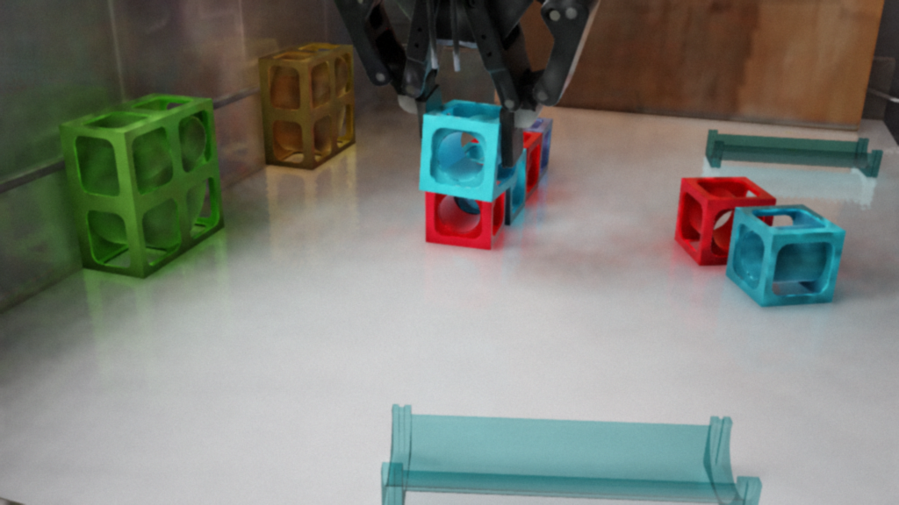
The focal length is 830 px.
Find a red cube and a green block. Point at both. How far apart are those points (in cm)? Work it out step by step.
Red cube: pixel (704, 215), depth ≈ 51.8 cm
Green block: pixel (148, 161), depth ≈ 48.7 cm
Offset in the image plane ≈ 33.6 cm
Depth offset = 51.8 - 48.7 = 3.1 cm
Total distance = sqrt(offset in the image plane^2 + depth offset^2) = sqrt(33.6^2 + 3.1^2) = 33.7 cm
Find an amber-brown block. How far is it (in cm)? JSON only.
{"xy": [323, 92], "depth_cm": 69.8}
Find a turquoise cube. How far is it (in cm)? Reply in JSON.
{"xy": [453, 162], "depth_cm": 48.7}
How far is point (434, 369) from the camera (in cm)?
41.0
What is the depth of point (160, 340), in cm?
43.1
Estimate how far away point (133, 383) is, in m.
0.393
